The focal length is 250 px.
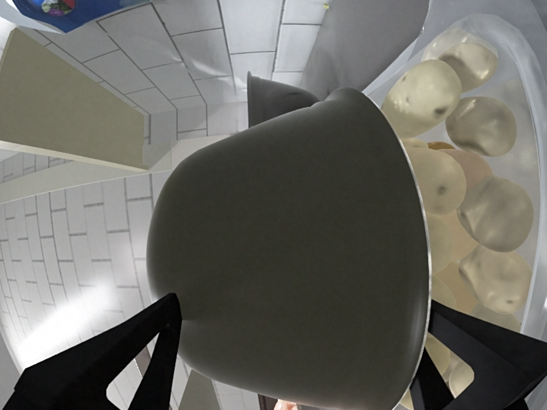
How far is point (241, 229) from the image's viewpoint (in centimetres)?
10.0

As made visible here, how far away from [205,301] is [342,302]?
2.29 inches

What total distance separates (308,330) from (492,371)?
0.220 ft

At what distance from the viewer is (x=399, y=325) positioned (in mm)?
76

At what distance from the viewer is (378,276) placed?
0.079 meters

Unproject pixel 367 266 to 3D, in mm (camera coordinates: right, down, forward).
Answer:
(33, 22, 82)

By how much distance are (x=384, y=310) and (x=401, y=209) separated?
0.037 metres

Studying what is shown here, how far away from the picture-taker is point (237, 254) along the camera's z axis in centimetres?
9.8

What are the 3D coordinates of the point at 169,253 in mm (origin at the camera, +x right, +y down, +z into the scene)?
(-49, 22, 109)

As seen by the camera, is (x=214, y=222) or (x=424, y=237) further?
(x=214, y=222)

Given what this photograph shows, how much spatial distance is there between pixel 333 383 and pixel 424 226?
7.8 cm

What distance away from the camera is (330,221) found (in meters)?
0.089

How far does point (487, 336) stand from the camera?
1.72 inches

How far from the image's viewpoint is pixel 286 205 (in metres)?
0.097

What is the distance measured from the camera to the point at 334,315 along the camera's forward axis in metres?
0.083

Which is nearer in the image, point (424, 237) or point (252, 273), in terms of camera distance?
point (424, 237)
